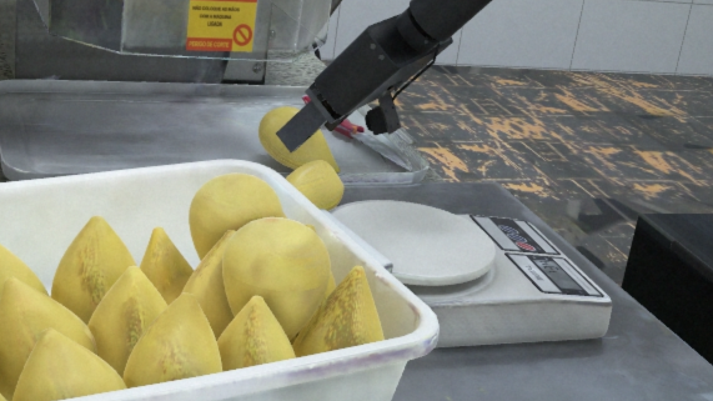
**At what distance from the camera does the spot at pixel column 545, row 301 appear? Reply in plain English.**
That's 2.7 ft.

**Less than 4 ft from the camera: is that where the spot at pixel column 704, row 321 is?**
Nope.

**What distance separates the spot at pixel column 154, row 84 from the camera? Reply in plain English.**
About 4.1 ft from the camera.

